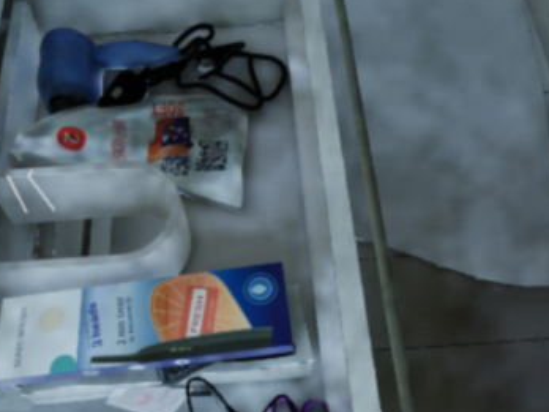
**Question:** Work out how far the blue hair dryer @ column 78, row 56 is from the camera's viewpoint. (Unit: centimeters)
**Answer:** 76.2 cm.

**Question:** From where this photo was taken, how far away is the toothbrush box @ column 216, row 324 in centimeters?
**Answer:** 57.9 cm.

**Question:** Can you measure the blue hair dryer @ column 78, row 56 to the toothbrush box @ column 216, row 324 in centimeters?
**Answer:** 38.3 cm.

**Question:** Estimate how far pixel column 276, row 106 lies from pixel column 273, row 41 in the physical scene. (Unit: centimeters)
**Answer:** 10.8 cm.

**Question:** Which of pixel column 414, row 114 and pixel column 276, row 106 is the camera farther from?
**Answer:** Pixel column 414, row 114.

